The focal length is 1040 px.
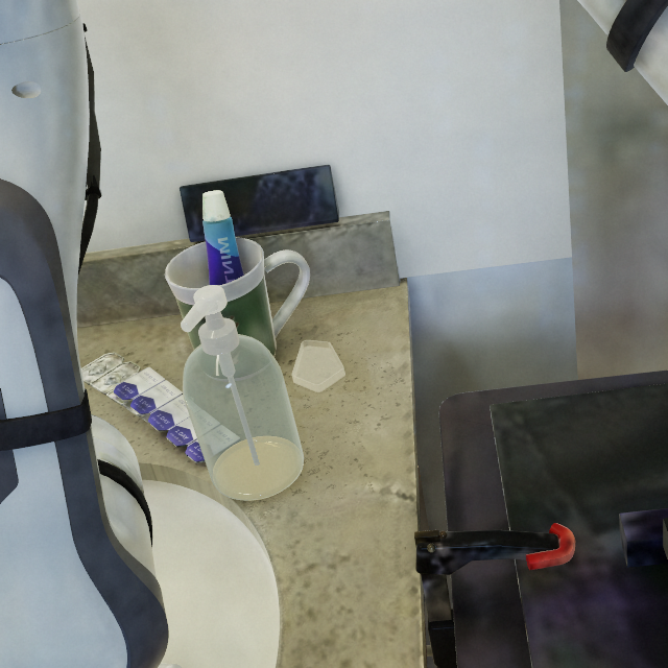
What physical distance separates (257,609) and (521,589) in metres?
0.239

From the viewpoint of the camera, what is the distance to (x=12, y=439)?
424mm

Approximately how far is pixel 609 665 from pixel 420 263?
0.510 meters

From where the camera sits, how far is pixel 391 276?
105.1 centimetres

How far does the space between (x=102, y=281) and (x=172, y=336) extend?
93mm

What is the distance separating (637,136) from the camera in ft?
3.424

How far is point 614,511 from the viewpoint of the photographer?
0.745 metres

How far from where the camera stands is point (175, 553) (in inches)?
36.18

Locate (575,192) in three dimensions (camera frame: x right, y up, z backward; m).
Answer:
(0.250, 0.146, -1.081)

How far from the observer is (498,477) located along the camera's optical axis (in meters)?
0.815

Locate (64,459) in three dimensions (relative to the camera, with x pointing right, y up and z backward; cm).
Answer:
(-11.3, -5.3, -43.7)

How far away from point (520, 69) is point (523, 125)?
5.5 centimetres

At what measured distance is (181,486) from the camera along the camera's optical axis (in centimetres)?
89.6

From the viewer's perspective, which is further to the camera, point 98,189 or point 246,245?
point 246,245

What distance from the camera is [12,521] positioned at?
0.438m

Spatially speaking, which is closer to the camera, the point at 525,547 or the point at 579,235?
the point at 525,547

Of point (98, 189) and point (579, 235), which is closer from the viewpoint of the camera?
point (98, 189)
